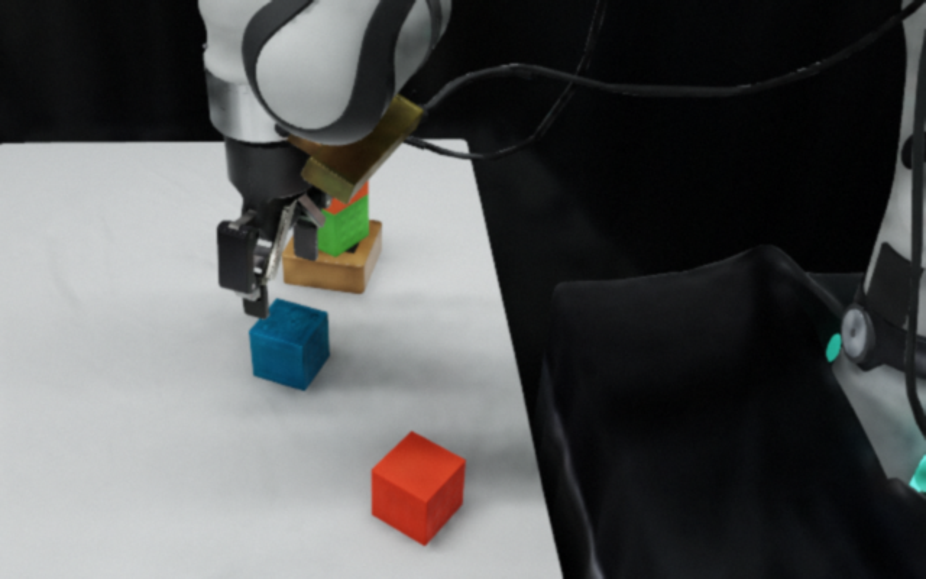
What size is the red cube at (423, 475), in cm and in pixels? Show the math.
True size: about 7.3 cm
Endpoints: (393, 526), (441, 447)
Size in pixels = sqrt((441 - 393)^2 + (526 - 447)^2) = 92 px
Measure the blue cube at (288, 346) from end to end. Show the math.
True size: about 7.6 cm
Endpoints: (278, 383), (300, 304)
Size in pixels = sqrt((300 - 278)^2 + (383 - 304)^2) = 82 px
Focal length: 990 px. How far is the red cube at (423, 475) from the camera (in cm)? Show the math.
Depth = focal length * true size / size in pixels = 990 * 7.3 / 92 = 78.6 cm
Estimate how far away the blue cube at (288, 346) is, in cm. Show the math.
Depth = focal length * true size / size in pixels = 990 * 7.6 / 82 = 91.8 cm
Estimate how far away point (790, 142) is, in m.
1.573
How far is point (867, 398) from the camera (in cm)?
75.4
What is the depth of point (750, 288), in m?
0.863
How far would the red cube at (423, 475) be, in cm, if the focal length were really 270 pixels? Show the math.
Depth = focal length * true size / size in pixels = 270 * 7.3 / 92 = 21.4 cm
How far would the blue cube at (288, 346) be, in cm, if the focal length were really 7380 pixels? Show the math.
Depth = focal length * true size / size in pixels = 7380 * 7.6 / 82 = 684.0 cm
